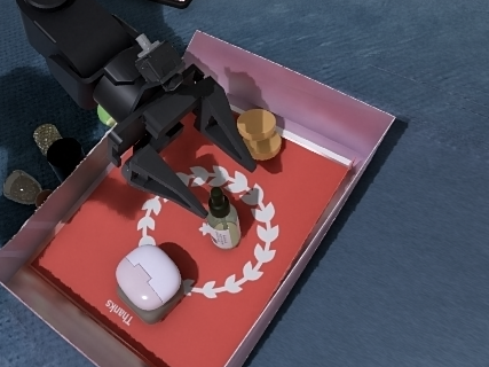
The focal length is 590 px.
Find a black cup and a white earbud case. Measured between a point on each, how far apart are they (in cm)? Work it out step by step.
Black cup: pixel (72, 153), depth: about 61.5 cm
White earbud case: pixel (137, 270), depth: about 49.3 cm
Gap in the image plane: about 11.8 cm
Depth gap = 61.5 - 49.3 = 12.2 cm
Distance = sqrt(gap in the image plane^2 + depth gap^2) = sqrt(11.8^2 + 12.2^2) = 17.0 cm
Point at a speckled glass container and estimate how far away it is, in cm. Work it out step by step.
Location: (28, 192)
Edge pixels: (5, 178), (36, 197)
Apparent size = sqrt((36 - 5)^2 + (197 - 178)^2) = 36 px
Physical size: about 3.6 cm
Depth = focal length * physical size / apparent size = 590 * 3.6 / 36 = 59.0 cm
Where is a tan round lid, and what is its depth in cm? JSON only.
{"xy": [251, 131], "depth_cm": 57.8}
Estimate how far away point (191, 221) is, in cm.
56.4
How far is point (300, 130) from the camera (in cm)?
61.1
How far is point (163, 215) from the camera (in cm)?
57.3
